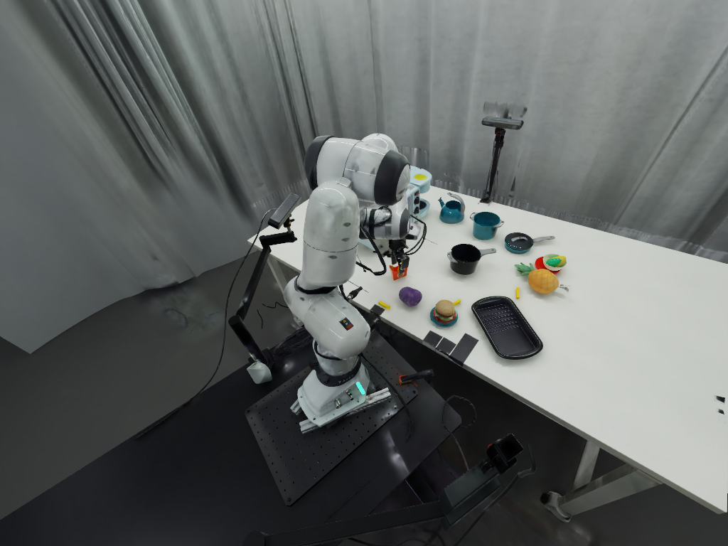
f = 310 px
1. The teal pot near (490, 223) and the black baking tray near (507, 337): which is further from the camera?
teal pot
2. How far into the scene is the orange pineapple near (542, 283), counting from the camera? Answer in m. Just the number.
1.10
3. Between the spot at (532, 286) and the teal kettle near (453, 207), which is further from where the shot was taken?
teal kettle near (453, 207)
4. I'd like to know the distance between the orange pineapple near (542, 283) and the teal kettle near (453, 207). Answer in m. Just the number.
0.62
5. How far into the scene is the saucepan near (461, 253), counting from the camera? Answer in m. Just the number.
1.30
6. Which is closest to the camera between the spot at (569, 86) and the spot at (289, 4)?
spot at (569, 86)
